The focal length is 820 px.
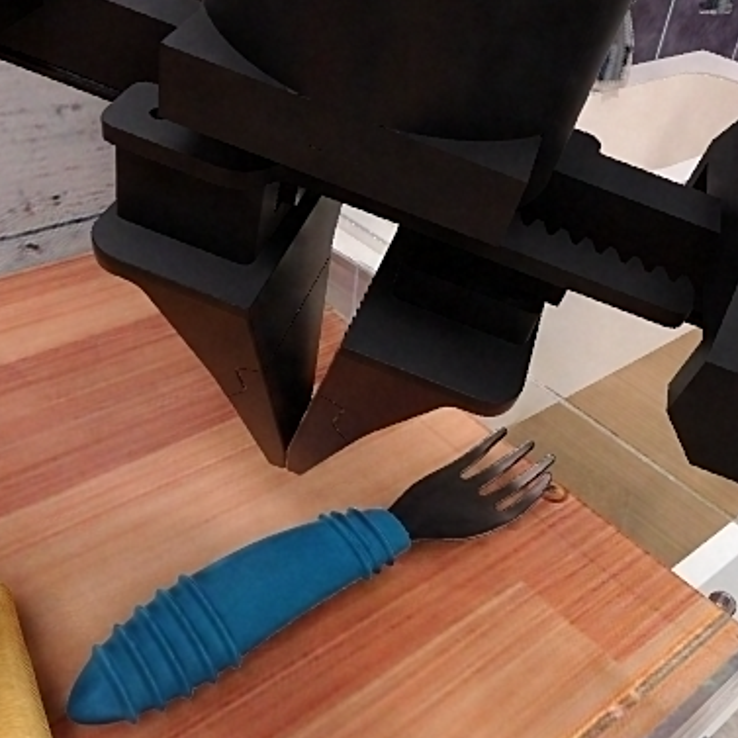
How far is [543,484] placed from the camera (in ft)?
0.742

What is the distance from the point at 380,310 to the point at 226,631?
78mm

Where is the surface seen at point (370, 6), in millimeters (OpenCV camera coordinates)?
(0, -39, 93)

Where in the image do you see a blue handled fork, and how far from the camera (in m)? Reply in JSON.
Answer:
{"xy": [292, 584], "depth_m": 0.176}

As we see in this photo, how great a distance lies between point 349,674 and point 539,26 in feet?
0.446

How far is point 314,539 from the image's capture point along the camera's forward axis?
187mm

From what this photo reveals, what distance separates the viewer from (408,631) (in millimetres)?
188

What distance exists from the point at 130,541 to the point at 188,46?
13.4 centimetres

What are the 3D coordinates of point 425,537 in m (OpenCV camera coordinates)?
(0.014, 0.043, 0.204)

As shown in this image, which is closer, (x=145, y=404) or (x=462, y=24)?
(x=462, y=24)

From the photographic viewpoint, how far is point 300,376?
174 millimetres

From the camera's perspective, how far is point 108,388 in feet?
0.817

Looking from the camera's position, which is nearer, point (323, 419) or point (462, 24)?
point (462, 24)

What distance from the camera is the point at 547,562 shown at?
20.9 centimetres

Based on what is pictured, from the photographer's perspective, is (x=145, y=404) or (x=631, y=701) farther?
(x=145, y=404)

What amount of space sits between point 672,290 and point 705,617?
11.1 centimetres

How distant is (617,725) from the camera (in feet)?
0.569

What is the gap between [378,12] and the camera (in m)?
0.094
